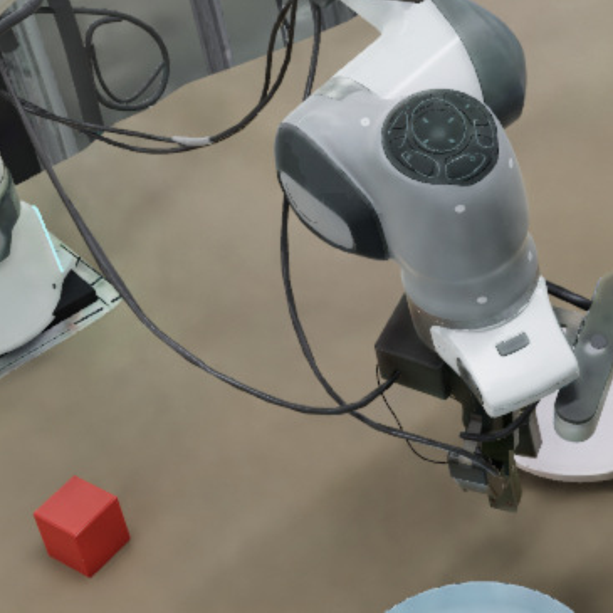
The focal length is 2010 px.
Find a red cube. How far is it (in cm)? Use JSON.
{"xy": [89, 511], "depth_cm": 158.8}
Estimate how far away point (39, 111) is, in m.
1.617
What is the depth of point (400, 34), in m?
1.300
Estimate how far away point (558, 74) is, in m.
2.055
